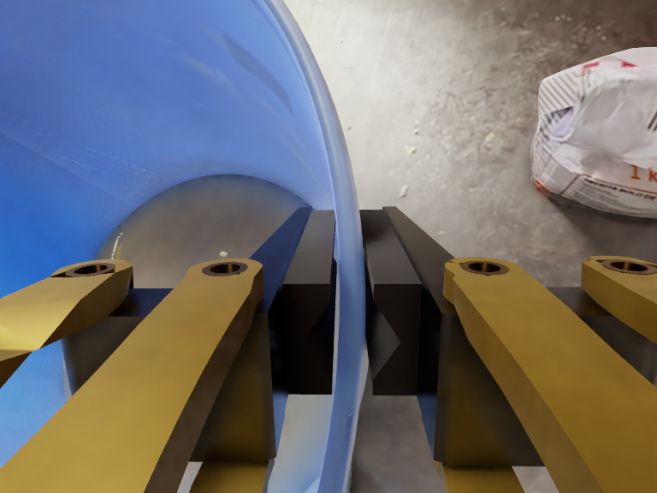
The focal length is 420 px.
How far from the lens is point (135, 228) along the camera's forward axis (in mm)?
315

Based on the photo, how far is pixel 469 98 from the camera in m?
0.33

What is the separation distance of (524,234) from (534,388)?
0.983 ft

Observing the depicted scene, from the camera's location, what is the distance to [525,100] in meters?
0.32

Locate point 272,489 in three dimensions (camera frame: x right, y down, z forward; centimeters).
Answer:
(-3.2, 13.8, 23.7)

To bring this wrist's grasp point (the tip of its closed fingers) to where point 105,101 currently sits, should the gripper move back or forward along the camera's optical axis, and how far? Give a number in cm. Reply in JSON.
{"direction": "forward", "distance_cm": 10.9}

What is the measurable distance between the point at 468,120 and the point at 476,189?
5.7 cm

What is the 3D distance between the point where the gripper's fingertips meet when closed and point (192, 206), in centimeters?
20.3

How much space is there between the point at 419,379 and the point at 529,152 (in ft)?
0.95

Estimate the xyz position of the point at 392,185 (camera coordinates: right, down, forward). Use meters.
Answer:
(0.052, -0.050, 0.336)

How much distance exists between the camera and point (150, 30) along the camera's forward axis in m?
0.19

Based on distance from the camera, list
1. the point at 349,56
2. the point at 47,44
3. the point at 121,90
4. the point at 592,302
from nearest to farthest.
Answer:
the point at 592,302 → the point at 47,44 → the point at 121,90 → the point at 349,56

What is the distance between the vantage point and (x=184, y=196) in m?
0.31

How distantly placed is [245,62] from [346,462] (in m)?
0.15

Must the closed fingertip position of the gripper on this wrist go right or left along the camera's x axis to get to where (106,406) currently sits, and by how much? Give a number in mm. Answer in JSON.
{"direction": "left", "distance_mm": 21}

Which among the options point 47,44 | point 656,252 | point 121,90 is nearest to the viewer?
point 47,44

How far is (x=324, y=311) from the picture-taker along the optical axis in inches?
3.53

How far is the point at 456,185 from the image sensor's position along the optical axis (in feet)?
1.05

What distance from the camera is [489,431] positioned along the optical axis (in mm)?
55

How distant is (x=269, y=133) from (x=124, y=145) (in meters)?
0.12

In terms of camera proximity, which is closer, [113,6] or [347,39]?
[113,6]

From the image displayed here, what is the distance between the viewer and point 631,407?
0.03 m

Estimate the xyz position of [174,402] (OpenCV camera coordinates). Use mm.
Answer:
(-10, 10, 28)

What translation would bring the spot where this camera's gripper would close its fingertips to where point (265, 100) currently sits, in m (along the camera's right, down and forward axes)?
(-0.034, -0.063, 0.053)

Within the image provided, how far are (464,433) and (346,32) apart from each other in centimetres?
38.7

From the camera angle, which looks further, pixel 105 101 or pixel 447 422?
pixel 105 101

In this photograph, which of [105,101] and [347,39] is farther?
[347,39]
